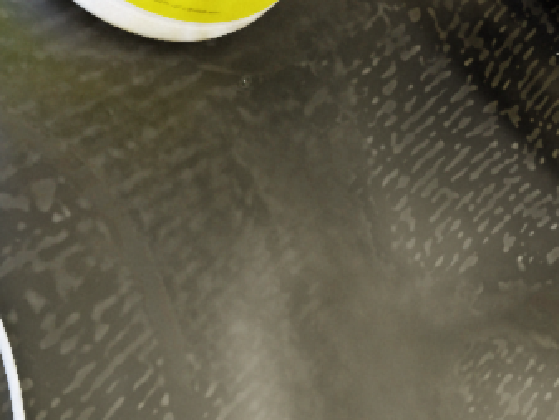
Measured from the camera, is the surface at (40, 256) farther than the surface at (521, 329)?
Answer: no
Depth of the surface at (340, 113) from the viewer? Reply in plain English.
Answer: The depth is 41.3 centimetres.
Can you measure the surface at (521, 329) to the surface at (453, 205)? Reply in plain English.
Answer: Just about 5.0 centimetres.
